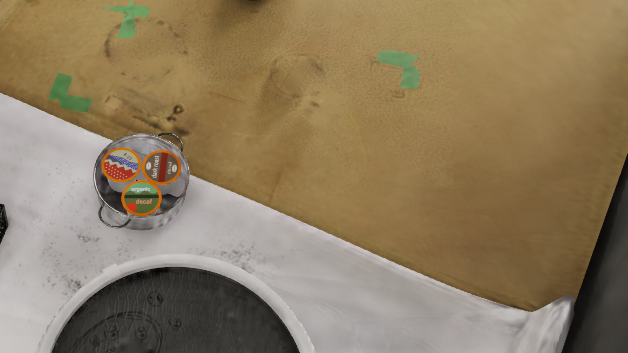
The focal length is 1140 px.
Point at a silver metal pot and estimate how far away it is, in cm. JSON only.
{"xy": [109, 203], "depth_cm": 146.9}
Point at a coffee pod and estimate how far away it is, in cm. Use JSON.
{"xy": [119, 175], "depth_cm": 144.0}
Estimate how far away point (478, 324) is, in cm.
141.5
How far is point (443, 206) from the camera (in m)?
1.50
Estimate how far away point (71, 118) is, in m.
1.53
